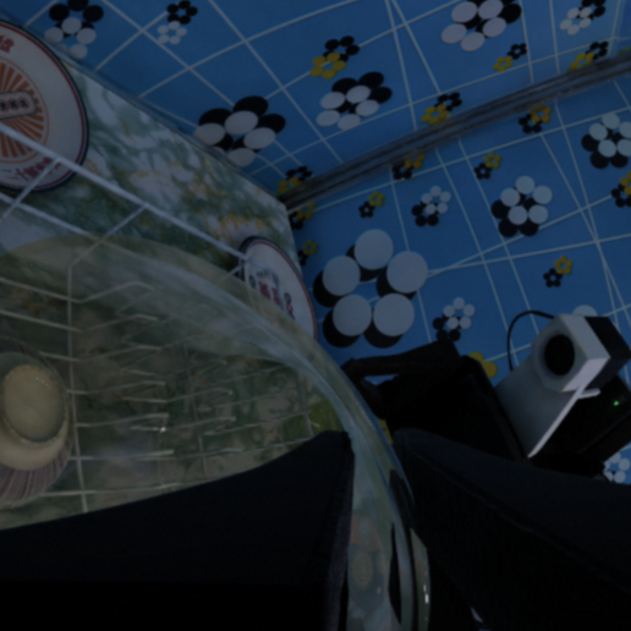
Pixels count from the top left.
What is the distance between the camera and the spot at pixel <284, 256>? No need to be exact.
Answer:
~0.75 m.
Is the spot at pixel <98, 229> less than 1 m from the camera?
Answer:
Yes.
